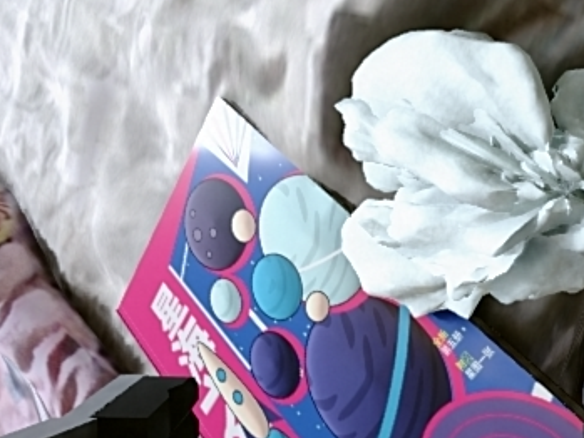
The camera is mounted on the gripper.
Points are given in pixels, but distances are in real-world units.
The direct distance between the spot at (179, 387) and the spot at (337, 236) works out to 10 cm.
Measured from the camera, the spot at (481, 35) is 12 cm away.
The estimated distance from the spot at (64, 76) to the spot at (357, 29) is 26 cm.
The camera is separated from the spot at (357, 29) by 13 cm.
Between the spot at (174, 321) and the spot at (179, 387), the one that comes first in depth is the spot at (179, 387).
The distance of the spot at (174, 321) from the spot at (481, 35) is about 21 cm.
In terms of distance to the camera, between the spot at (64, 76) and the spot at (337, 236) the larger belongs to the spot at (64, 76).
